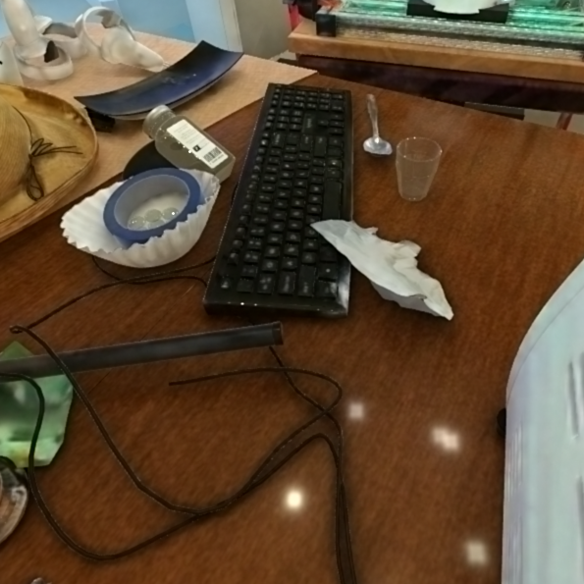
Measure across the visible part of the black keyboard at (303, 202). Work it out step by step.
True size ≈ 13.8 cm
Endpoints: (233, 198), (352, 205)
Apparent size = √((352 - 233)² + (205 - 198)²) = 119 px
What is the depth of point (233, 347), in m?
0.334
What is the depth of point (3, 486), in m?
0.296
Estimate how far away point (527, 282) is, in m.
0.435
